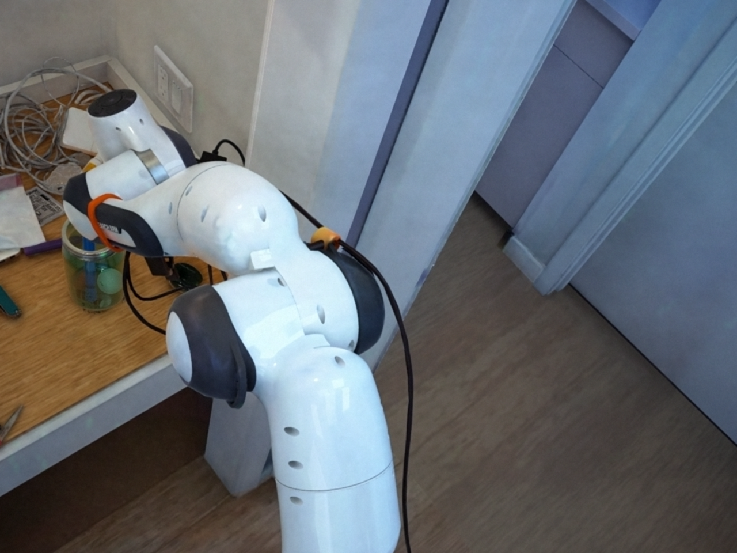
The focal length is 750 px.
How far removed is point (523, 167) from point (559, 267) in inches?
13.05

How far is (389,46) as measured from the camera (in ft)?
2.468

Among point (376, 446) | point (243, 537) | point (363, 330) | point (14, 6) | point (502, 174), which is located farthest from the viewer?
point (502, 174)

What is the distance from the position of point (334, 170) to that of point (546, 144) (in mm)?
1474

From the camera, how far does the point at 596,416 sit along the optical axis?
226.8 cm

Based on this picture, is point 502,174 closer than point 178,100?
No

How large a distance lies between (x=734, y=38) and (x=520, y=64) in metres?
1.055

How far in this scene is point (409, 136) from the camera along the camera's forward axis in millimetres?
918

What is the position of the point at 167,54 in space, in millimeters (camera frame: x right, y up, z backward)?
(-358, 396, -1343)

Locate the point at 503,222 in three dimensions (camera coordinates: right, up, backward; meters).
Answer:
(0.469, 0.187, -2.617)

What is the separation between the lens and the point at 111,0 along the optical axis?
1418 mm

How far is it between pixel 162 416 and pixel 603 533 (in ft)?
4.039

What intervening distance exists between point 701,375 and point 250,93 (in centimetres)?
174.0

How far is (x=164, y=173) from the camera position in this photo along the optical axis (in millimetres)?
987

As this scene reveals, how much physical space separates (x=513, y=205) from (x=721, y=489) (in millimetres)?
1058

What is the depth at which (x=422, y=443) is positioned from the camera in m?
2.086

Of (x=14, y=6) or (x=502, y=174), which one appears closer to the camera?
(x=14, y=6)

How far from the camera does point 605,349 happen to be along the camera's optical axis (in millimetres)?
2415

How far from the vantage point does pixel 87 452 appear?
1860 millimetres

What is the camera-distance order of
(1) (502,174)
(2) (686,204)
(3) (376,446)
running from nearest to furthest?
(3) (376,446)
(2) (686,204)
(1) (502,174)

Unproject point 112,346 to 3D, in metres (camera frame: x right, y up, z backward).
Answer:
(-0.423, -0.115, -1.244)

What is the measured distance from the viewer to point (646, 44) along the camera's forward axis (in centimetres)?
182.8

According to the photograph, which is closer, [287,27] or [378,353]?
[287,27]
